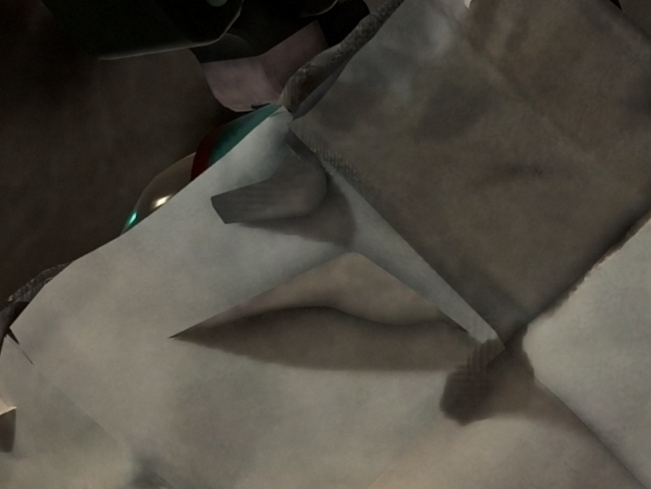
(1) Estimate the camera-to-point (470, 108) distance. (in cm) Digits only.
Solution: 44.8
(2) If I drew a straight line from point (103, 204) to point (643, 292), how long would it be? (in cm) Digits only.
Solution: 16.8
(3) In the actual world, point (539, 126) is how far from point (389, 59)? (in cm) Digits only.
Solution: 2.5
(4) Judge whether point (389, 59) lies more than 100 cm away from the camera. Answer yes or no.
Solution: No.
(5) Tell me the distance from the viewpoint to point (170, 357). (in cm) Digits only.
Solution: 45.3
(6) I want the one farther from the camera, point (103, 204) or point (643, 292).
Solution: point (103, 204)
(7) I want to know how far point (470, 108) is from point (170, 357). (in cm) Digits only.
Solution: 5.6
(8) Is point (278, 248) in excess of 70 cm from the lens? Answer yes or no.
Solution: No.
